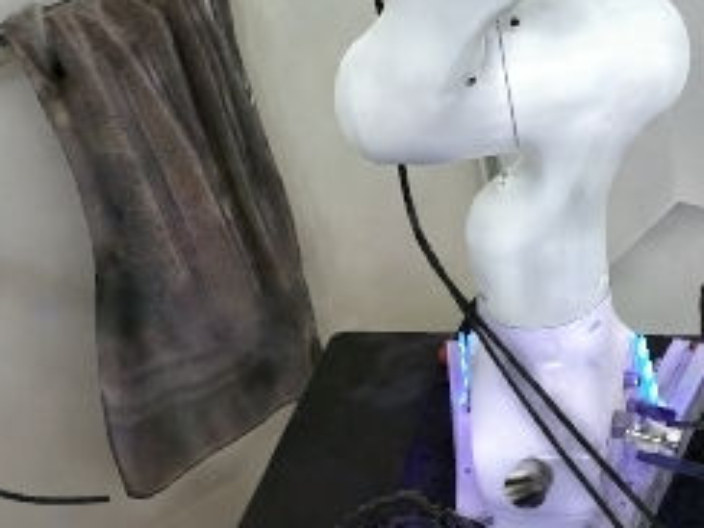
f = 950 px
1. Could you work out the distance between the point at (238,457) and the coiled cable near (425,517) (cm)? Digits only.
94
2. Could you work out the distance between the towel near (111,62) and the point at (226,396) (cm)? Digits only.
53
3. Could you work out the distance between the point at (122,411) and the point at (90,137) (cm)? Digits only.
38
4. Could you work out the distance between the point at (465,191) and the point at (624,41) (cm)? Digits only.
129
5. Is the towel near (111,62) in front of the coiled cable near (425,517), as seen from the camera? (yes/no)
no
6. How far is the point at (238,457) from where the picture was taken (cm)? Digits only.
166
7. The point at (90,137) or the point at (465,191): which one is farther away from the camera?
point at (465,191)
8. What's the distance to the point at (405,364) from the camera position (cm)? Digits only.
107
